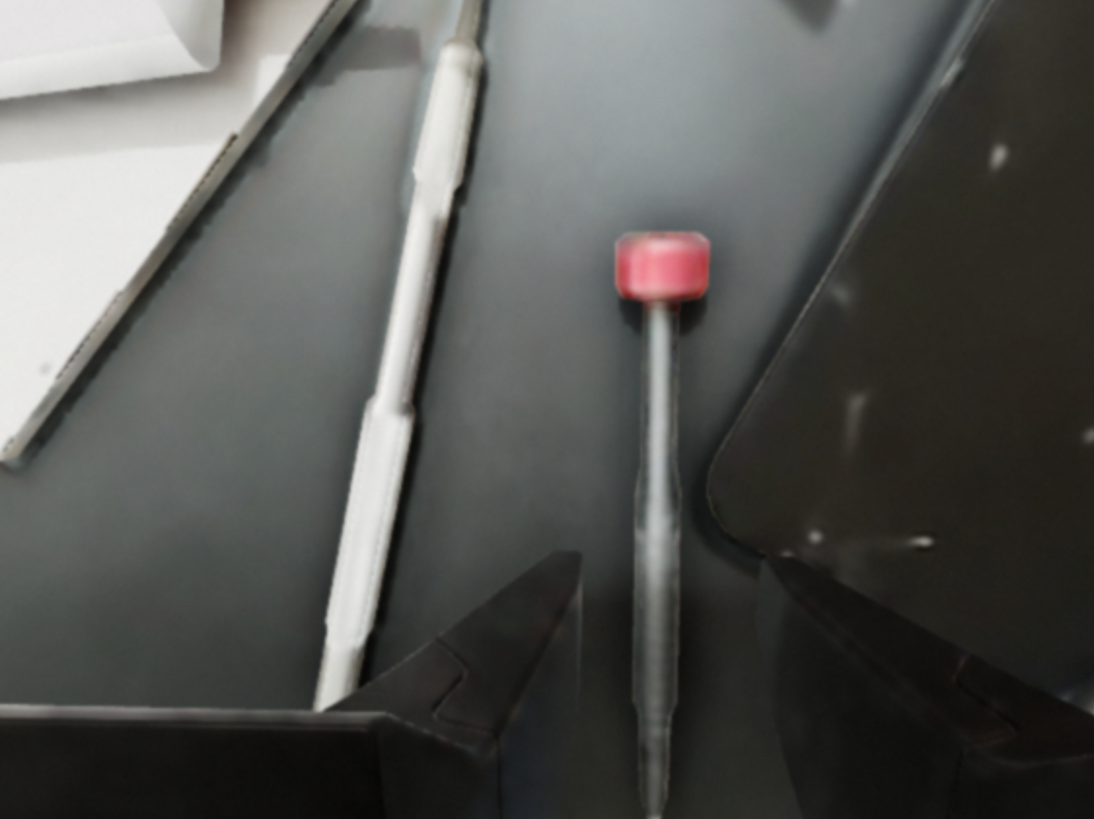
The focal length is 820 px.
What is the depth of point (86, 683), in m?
0.144
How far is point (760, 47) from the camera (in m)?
0.122
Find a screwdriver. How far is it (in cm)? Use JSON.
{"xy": [682, 265], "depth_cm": 11.7}
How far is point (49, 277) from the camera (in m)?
0.124
